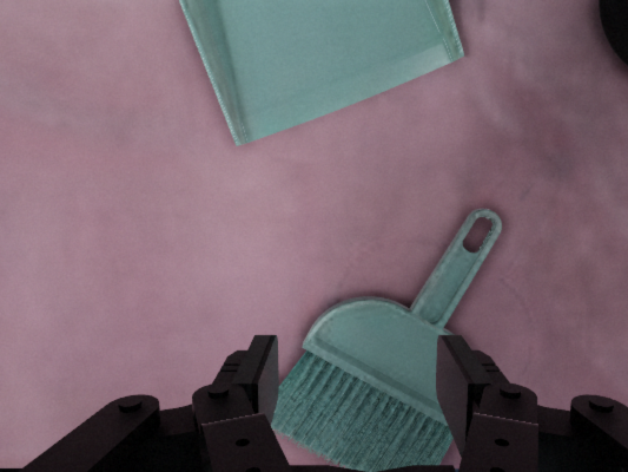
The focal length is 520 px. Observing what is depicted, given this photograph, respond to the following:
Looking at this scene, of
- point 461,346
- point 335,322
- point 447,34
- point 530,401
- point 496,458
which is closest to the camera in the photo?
point 496,458

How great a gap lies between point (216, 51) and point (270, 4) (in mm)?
42

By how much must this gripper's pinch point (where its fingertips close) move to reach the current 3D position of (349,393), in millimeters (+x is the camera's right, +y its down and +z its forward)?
(9, 60, 169)

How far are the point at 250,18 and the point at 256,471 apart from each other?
0.277 meters

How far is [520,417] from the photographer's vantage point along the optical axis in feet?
0.353

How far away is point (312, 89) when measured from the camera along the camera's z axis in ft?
1.013

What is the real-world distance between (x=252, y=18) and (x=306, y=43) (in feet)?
0.114

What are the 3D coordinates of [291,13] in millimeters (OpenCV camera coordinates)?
(-13, -130, 303)

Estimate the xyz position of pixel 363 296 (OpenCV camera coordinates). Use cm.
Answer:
(3.2, 3.9, 32.8)

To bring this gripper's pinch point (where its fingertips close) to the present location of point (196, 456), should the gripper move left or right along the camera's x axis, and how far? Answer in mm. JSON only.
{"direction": "left", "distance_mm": 40}

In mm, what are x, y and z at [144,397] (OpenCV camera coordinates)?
(-39, 37, 121)

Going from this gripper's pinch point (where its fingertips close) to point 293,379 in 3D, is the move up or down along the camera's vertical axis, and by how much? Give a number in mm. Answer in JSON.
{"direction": "down", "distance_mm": 50}

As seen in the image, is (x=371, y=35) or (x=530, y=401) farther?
(x=371, y=35)

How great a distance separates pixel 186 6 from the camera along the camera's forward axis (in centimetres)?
28.5

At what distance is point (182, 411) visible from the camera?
12.4cm

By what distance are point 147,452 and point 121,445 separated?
0.037 ft

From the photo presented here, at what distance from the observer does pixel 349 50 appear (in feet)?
0.998

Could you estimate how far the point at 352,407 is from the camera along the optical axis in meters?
0.332

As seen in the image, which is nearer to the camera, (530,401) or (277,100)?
(530,401)

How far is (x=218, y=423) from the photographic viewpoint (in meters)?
0.099

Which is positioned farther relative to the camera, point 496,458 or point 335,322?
point 335,322

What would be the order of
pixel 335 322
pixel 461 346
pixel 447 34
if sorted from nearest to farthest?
1. pixel 461 346
2. pixel 447 34
3. pixel 335 322

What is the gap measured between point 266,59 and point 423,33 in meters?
0.094

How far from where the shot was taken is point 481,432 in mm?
93

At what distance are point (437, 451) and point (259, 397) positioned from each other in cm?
24.4

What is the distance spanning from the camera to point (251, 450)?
0.090 meters

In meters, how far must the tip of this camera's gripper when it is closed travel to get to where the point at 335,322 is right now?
0.165
